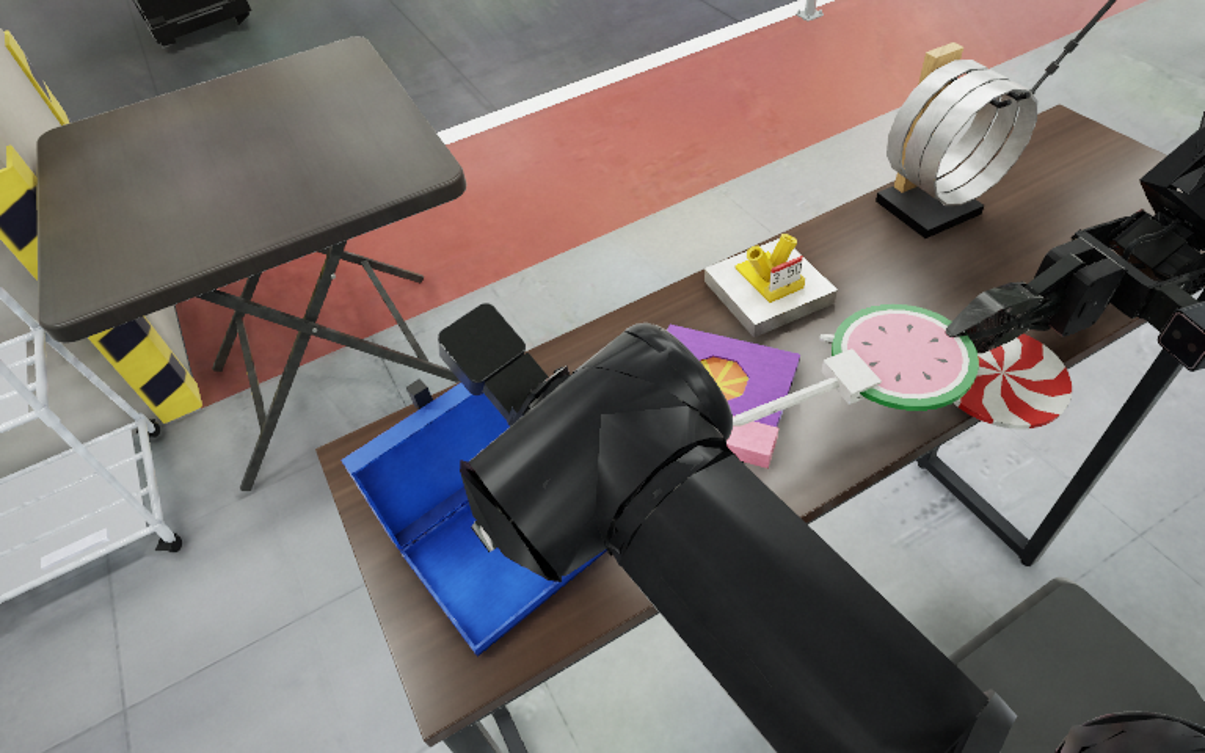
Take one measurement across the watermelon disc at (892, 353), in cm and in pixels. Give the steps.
True size ~ 13.1 cm
Edges: (834, 334), (973, 380)
Size in pixels = sqrt((973 - 834)**2 + (380 - 334)**2) = 146 px
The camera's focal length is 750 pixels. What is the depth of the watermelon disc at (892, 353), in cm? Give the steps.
Distance = focal length * true size / size in pixels = 750 * 13.1 / 146 = 67.3 cm
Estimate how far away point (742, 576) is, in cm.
29.2
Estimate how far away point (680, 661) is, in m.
1.51
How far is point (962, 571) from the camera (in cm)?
157.7
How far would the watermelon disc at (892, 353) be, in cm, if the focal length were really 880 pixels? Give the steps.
Distance = focal length * true size / size in pixels = 880 * 13.1 / 146 = 79.0 cm
